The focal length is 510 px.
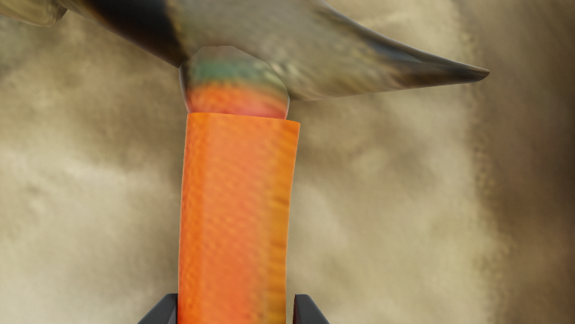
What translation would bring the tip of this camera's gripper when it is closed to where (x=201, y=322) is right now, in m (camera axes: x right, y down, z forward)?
(-0.005, -0.003, -0.015)

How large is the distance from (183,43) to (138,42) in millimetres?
11

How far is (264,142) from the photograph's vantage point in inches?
3.96

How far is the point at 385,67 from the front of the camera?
0.356ft

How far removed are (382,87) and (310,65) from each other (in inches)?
0.73

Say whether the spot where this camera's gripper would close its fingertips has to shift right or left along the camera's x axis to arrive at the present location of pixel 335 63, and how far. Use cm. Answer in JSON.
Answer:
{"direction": "right", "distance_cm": 2.1}

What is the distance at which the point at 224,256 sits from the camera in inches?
3.87

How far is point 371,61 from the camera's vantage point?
10.7 cm

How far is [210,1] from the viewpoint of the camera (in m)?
0.098

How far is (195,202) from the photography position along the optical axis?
0.324 ft

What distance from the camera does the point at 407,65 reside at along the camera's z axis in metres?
0.109

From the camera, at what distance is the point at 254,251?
9.9 cm

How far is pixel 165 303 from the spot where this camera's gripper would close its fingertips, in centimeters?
1.8

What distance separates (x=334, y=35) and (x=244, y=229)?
1.71 inches

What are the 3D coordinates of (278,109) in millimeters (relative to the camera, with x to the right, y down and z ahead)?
(-2, -11, 105)

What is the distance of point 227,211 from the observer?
0.099 m

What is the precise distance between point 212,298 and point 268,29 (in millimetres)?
53

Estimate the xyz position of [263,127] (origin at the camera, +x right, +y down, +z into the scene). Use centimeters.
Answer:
(-0.5, -0.7, 10.1)

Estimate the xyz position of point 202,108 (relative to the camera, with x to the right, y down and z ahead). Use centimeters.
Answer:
(-1.7, -1.1, 10.2)

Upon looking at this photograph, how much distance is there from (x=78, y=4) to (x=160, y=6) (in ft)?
0.055
